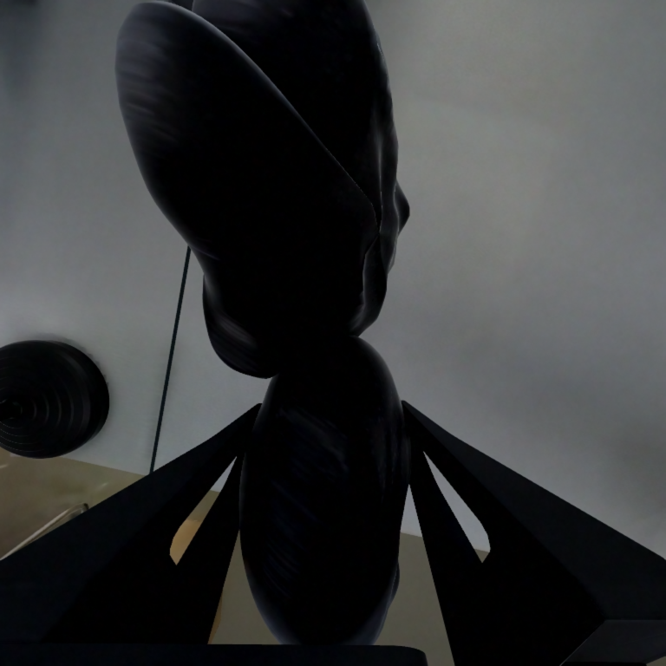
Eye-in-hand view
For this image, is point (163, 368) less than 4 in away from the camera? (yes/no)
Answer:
No
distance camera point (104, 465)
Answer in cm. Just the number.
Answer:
21.3
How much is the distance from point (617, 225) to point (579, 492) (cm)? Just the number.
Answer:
26.3
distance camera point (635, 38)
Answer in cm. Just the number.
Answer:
17.5
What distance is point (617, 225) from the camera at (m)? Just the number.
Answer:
0.190
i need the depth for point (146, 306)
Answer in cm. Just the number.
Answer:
19.8
